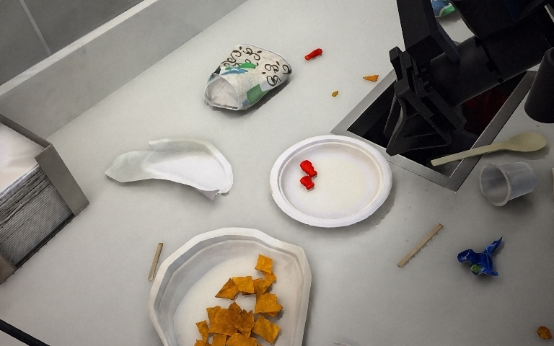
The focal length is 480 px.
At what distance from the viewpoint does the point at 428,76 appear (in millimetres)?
487

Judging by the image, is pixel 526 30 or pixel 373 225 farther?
pixel 373 225

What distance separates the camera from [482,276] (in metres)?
0.502

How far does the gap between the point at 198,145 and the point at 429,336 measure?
38.1 centimetres

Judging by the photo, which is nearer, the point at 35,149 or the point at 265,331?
the point at 265,331

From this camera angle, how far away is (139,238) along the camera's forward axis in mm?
578

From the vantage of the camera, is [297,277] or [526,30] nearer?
[526,30]

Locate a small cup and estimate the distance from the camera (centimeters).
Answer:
(514, 185), 53.0 centimeters

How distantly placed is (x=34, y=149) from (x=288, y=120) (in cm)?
33.3

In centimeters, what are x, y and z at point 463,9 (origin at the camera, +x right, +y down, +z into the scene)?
(16.8, -14.8, 42.9)

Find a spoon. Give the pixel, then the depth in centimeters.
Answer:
(528, 138), 61.8 centimeters

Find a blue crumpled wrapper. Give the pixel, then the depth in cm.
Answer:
(485, 262), 49.9 cm

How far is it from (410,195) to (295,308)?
203 millimetres

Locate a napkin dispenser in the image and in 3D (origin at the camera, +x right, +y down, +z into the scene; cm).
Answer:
(73, 195), at (-25.4, 2.8, 59.5)

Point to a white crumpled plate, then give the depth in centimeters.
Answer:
(187,154), 66.4 centimeters

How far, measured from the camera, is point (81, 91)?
0.731 meters

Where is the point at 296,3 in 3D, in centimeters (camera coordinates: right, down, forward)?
(3.8, -32.5, 91.0)

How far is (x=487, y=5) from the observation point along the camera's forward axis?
41.6 centimetres

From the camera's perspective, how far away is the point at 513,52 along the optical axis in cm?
45.3

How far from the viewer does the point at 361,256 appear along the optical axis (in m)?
0.532

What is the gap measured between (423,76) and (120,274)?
1.308ft

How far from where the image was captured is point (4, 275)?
0.553 m
